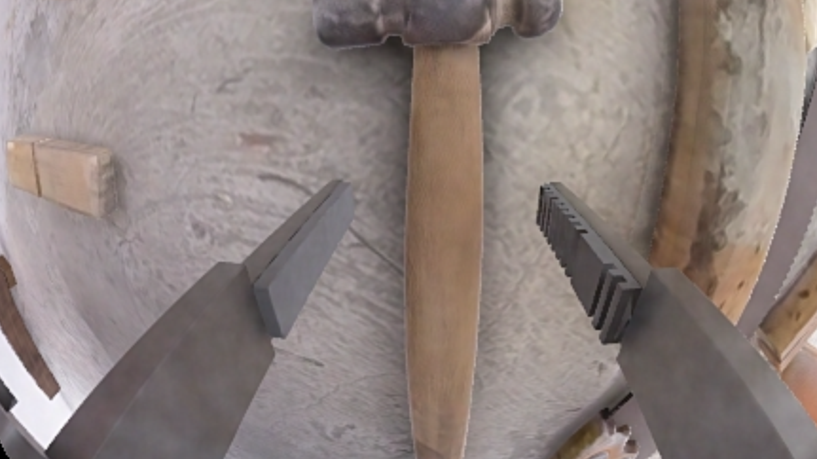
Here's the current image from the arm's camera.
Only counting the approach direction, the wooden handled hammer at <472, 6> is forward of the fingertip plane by 0.6 cm.
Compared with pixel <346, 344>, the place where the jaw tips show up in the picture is higher.
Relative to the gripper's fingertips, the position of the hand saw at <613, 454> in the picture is lower.
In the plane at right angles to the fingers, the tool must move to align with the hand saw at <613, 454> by 13.4 cm to the right and 20.3 cm down.
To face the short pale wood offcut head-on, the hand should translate 22.4 cm to the left and 1.7 cm up.
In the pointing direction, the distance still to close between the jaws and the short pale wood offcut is 1.6 cm.
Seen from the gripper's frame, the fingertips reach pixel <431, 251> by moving 0.5 cm to the left, 2.2 cm down and 1.0 cm forward.
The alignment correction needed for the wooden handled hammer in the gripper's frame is 0.7 cm to the right and 5.7 cm up.
